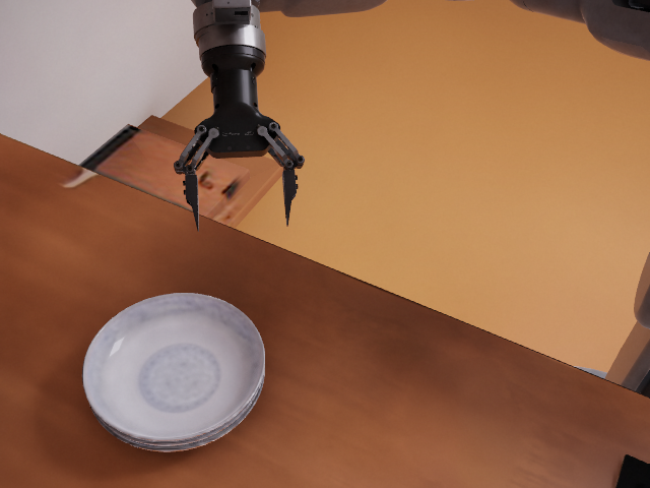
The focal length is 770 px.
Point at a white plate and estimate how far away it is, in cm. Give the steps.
Pixel: (157, 386)
Endpoints: (82, 367), (265, 367)
Apparent span = 265 − 82 = 183 px
Actual span ≈ 20.5 cm
Depth = focal length × actual span ÷ apparent span = 770 × 20.5 ÷ 183 = 86.3 cm
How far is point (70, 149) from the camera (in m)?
2.368
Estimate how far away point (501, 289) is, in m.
2.216
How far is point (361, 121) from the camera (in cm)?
276.0
